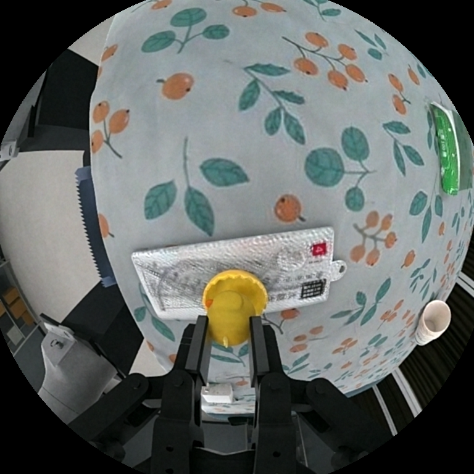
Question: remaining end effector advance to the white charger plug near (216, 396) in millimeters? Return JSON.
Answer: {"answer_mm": 27}

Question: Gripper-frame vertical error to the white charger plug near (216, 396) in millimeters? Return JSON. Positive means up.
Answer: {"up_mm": -225}

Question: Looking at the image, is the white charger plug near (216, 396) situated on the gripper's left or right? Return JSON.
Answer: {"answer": "left"}

